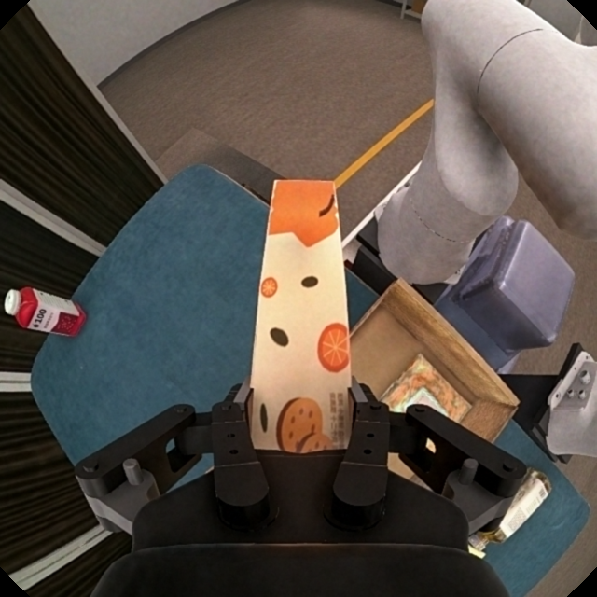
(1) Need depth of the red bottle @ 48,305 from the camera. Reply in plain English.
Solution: In camera coordinates, the red bottle @ 48,305 has a depth of 0.354 m.
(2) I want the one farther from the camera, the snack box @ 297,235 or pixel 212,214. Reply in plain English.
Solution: Seen from the camera, of the snack box @ 297,235 and pixel 212,214 the further one is pixel 212,214.
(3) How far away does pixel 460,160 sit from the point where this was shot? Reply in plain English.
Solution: Looking through the camera, pixel 460,160 is about 0.201 m away.
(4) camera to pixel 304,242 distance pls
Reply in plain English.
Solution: Looking through the camera, pixel 304,242 is about 0.184 m away.
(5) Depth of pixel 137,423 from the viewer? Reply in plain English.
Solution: Measured from the camera, pixel 137,423 is 0.411 m away.
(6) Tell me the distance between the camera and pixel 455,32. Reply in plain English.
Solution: The camera sees pixel 455,32 at a depth of 0.111 m.
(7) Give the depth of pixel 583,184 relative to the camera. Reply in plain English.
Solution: The distance from the camera to pixel 583,184 comes out to 0.080 m.
